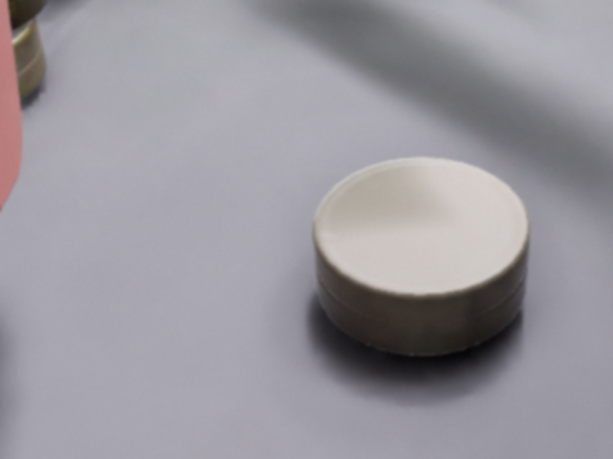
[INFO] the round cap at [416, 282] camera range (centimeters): 16
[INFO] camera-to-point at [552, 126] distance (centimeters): 21
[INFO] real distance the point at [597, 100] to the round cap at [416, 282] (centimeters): 8
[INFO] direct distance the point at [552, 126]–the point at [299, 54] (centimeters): 6
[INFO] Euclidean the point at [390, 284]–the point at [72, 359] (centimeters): 5
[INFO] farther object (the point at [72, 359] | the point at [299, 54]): point at [299, 54]
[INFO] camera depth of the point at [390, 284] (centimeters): 16
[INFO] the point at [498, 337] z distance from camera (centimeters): 17
